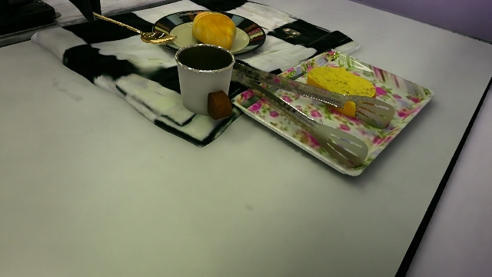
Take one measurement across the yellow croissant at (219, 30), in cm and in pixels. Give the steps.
Physical size: about 8.8 cm
Opposite edges: (192, 23), (235, 35)
Apparent size = sqrt((235 - 192)^2 + (35 - 23)^2) = 45 px
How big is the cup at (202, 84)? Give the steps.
Physical size: about 10.2 cm
Opposite edges: (201, 115), (205, 43)
Apparent size = sqrt((205 - 201)^2 + (115 - 43)^2) = 72 px
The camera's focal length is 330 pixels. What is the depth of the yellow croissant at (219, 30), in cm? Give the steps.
Distance = focal length * physical size / apparent size = 330 * 8.8 / 45 = 64.5 cm
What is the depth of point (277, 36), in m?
0.71
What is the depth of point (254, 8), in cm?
84.1
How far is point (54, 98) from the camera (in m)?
0.49
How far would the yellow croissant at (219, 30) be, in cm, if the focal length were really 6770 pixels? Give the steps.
Distance = focal length * physical size / apparent size = 6770 * 8.8 / 45 = 1323.9 cm
